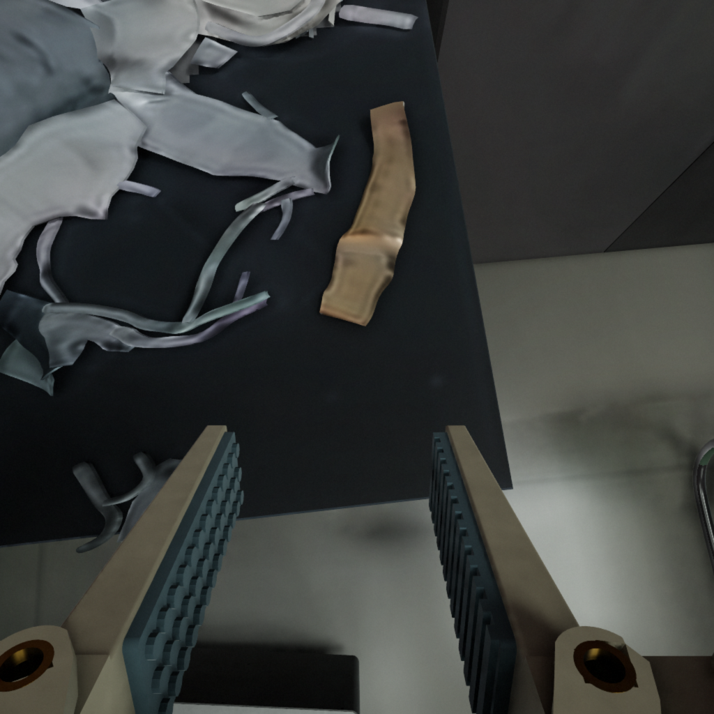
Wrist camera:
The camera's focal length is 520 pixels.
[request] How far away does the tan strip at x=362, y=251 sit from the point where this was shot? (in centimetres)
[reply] Around 29.9 centimetres.
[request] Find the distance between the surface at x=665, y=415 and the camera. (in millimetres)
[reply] About 1050 millimetres.
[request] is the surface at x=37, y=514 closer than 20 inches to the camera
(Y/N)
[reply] Y
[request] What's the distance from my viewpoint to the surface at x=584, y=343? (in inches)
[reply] The depth is 42.9 inches.
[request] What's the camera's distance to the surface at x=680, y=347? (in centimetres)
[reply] It's roughly 108.7 centimetres from the lens.
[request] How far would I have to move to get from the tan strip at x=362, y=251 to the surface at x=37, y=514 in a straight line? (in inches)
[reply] Best guess: 8.6 inches.
